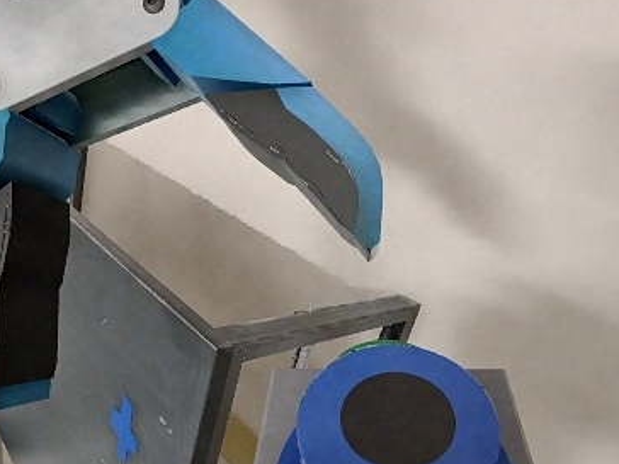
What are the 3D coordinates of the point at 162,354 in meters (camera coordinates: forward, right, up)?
(0.223, -0.068, -0.059)

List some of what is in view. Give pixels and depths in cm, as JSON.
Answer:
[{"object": "blue ribbed cylinder", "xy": [380, 444], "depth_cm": 8.5}]

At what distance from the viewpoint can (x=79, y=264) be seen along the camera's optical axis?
29.3 cm

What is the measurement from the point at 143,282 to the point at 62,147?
0.086 meters

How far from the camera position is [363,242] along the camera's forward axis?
0.128 metres

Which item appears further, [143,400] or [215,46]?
[143,400]

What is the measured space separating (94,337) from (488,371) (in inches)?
9.20

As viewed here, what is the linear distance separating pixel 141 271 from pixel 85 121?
0.097 meters

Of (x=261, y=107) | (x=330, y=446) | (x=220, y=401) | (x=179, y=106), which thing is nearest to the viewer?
(x=330, y=446)

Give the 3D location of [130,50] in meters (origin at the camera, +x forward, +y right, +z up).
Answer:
(0.146, -0.049, 0.050)

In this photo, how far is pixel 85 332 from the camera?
28.8 centimetres

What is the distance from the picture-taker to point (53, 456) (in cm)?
33.4

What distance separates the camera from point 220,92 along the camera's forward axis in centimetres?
15.0

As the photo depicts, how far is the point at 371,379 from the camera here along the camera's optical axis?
0.325ft

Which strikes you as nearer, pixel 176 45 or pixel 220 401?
pixel 176 45

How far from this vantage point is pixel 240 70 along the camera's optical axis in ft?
0.460

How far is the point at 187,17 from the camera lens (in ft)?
0.478

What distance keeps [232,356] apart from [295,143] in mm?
104
